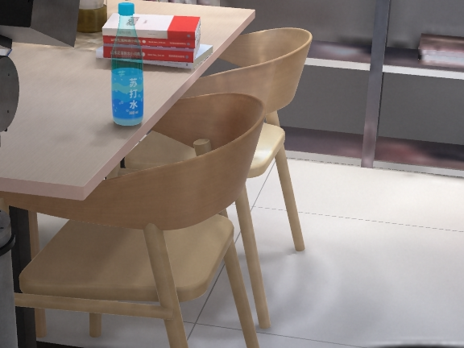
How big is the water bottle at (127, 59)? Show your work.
Real size ≈ 20.4 cm
Edges: (127, 16), (127, 125)
Size in pixels = 125 − 16 = 109 px
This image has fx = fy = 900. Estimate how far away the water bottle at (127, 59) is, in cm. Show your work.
Depth = focal length × real size ÷ size in pixels = 900 × 20.4 ÷ 109 = 168.4 cm
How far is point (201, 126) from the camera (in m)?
2.071
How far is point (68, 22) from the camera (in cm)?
130.5
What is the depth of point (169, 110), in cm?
209.9
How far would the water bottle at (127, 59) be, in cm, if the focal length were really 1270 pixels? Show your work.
Depth = focal length × real size ÷ size in pixels = 1270 × 20.4 ÷ 109 = 237.7 cm
